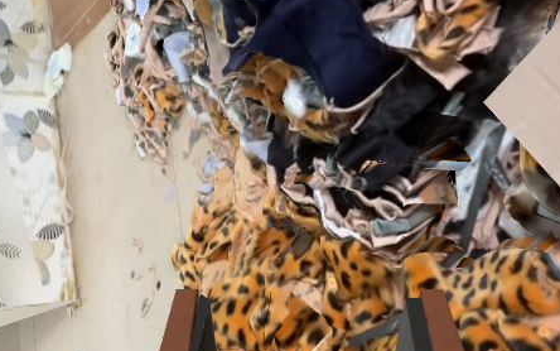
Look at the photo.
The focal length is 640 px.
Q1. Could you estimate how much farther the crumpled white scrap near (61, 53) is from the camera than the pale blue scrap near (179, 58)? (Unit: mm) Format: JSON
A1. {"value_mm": 379}

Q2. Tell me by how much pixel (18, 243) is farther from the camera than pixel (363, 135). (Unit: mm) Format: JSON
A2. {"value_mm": 568}

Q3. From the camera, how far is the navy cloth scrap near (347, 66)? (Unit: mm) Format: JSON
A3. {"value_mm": 501}

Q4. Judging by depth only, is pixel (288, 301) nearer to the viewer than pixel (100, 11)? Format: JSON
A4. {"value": true}

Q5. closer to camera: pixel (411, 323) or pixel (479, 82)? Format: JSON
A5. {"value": "pixel (411, 323)"}

